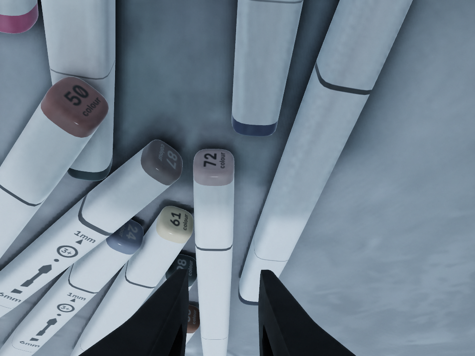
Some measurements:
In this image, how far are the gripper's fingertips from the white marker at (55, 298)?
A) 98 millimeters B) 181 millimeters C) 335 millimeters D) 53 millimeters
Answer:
A)
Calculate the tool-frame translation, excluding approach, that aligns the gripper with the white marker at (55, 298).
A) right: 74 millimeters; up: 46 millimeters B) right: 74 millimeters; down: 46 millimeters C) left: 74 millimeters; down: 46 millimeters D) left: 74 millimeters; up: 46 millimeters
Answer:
C)
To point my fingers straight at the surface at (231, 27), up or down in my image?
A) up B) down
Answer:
A)
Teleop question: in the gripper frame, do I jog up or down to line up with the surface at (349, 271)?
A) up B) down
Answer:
B)
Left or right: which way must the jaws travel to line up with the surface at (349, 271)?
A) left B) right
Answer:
B)
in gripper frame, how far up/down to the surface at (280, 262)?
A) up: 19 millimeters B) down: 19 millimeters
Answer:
B)
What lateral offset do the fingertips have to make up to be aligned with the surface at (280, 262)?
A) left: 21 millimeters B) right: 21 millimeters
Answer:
B)
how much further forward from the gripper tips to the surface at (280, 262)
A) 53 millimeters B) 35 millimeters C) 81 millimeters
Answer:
B)
